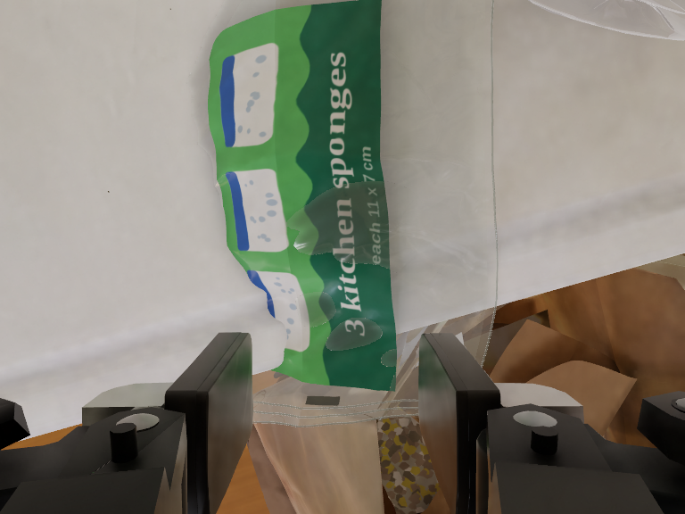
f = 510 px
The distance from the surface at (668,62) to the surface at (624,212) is five centimetres.
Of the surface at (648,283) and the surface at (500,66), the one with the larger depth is the surface at (648,283).
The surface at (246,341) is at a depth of ten centimetres.
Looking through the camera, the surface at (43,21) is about sixteen centimetres away.
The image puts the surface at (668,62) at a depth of sixteen centimetres.
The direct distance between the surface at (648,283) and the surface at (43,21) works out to thirty-five centimetres.
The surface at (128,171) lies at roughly sixteen centimetres from the camera.
